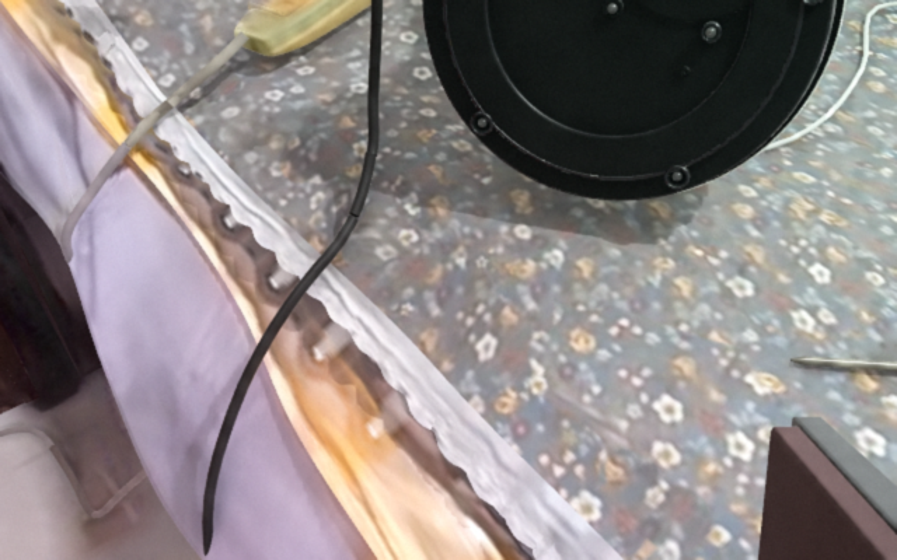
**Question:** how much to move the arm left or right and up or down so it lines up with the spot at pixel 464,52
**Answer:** You'd go 1.6 centimeters right and 5.0 centimeters up.

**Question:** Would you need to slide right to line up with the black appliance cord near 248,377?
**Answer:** no

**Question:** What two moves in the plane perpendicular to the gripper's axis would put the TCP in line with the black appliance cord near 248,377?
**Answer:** The gripper should go 9.7 centimeters left and 11.7 centimeters down.

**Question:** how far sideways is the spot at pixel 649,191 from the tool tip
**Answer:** I'd say 10.7 centimeters right.

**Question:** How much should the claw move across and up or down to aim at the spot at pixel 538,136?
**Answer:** Shift 5.3 centimeters right and 0.9 centimeters up.

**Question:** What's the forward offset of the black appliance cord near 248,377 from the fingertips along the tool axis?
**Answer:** Around 34.5 centimeters forward.

